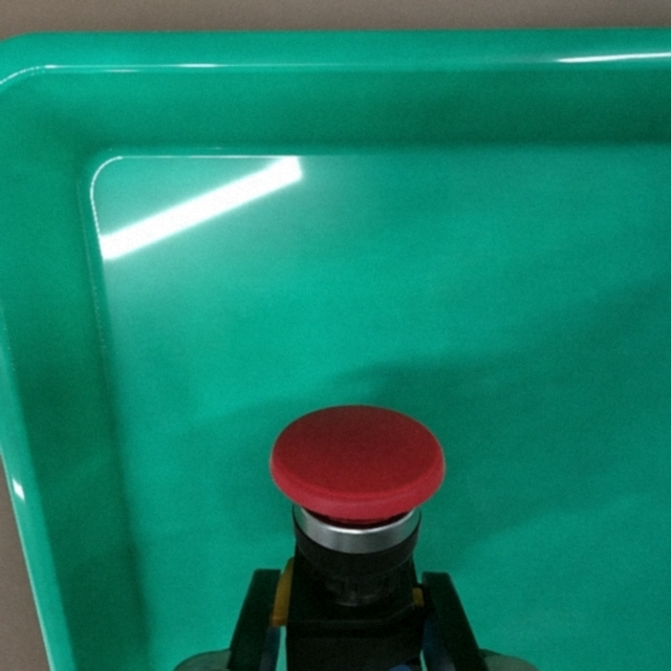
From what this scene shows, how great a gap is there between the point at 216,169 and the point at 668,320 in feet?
0.449

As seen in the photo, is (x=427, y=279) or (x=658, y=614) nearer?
(x=427, y=279)

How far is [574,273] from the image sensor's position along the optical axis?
13.7 centimetres

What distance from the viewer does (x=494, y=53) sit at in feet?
0.329

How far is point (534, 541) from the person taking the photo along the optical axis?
16.3 centimetres

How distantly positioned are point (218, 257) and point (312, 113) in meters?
0.047

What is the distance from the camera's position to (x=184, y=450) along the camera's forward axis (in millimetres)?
155

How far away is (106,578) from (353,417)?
0.107 metres

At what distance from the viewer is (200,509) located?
0.529 ft

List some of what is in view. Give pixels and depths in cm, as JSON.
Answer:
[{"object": "push button", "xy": [380, 467], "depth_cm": 9.6}]

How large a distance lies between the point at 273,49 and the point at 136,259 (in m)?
0.069

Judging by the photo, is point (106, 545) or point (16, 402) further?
point (106, 545)

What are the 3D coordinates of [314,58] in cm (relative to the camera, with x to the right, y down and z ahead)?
(-0.5, -5.8, 10.1)

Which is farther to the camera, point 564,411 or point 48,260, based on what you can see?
point 564,411

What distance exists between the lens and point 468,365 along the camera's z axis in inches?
5.74

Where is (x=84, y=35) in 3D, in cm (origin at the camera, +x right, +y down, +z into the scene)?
(-5.3, -6.3, 10.1)

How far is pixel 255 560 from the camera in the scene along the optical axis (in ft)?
0.548

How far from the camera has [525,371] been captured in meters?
0.146
